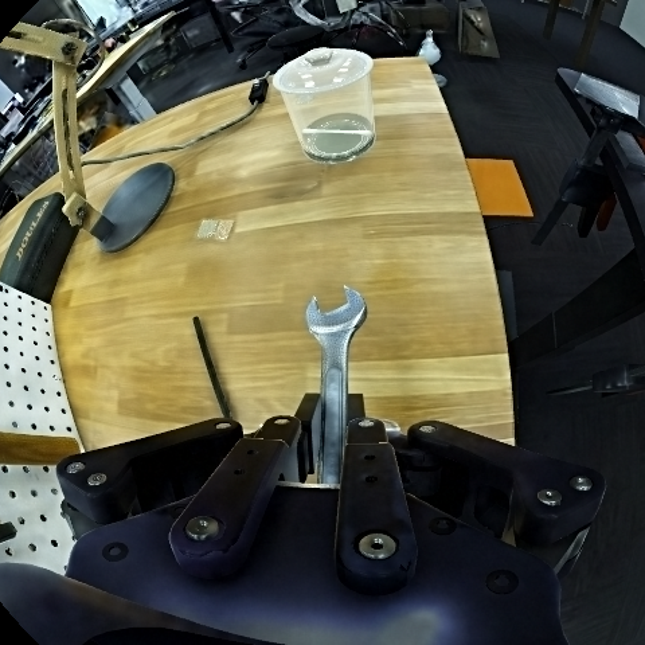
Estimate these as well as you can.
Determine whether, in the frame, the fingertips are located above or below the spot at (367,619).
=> In the frame, the fingertips are above the spot at (367,619).
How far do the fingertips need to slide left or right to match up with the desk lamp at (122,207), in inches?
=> That's 12.3 inches left.
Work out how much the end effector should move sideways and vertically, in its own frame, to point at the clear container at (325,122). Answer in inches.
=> Go 0.6 inches left and 8.4 inches up.
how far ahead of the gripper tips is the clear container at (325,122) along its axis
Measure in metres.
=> Roughly 0.118 metres.
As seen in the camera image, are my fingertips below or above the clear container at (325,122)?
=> In the camera image, the fingertips are below the clear container at (325,122).
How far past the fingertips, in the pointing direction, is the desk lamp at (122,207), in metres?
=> I'd say 0.204 metres.
